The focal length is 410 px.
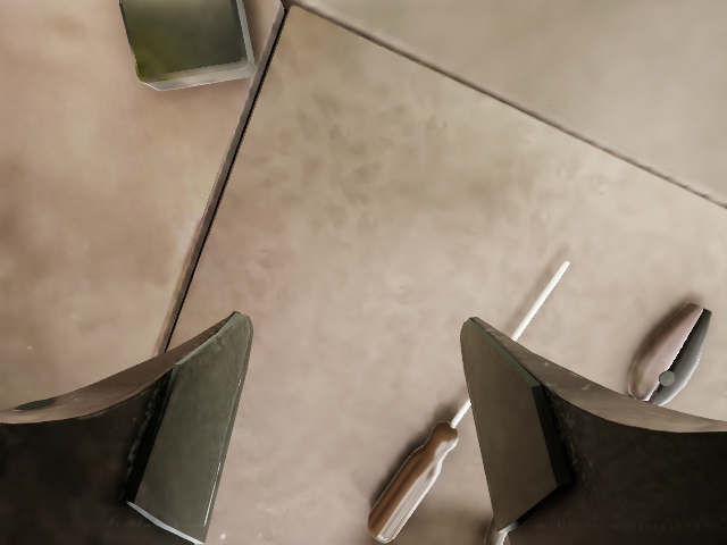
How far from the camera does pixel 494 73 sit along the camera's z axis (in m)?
0.188

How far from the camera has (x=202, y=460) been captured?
0.355ft

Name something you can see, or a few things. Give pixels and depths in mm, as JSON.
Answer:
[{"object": "pliers", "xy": [652, 384], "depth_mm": 208}]

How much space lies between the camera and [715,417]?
0.226m

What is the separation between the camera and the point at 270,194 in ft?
0.647

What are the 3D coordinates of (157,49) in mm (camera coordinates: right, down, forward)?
(-83, -90, 166)

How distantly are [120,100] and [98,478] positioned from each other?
0.175 meters

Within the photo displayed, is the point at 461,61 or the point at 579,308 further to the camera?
the point at 579,308

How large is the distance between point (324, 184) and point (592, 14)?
14.1 centimetres

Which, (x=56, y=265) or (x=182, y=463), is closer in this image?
(x=182, y=463)

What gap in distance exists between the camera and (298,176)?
0.196 m

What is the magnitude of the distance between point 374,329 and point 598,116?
0.147m

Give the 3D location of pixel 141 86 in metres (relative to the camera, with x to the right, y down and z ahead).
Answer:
(-0.100, -0.083, 0.186)

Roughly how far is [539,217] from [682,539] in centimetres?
16.8

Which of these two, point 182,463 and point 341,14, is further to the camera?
point 341,14

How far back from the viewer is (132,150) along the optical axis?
0.192m

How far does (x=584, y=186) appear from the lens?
19.9 centimetres

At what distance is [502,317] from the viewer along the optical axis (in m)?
0.212
